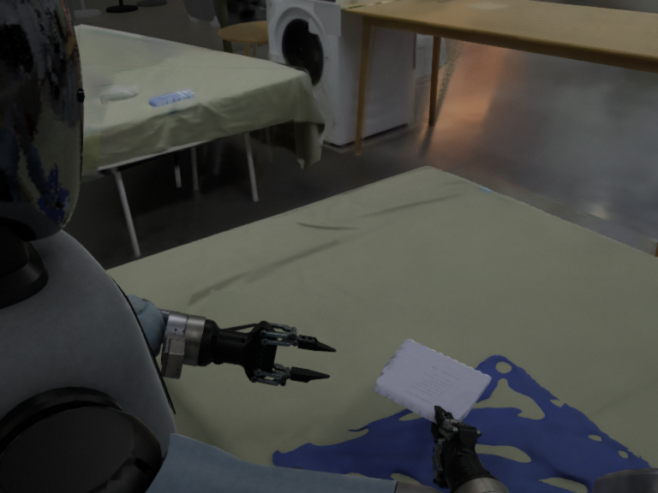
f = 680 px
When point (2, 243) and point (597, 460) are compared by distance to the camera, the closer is point (2, 243).
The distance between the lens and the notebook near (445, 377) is 41 inches.
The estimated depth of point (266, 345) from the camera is 39 inches.
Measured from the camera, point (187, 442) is 16 inches away.
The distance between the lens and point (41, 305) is 19 inches.
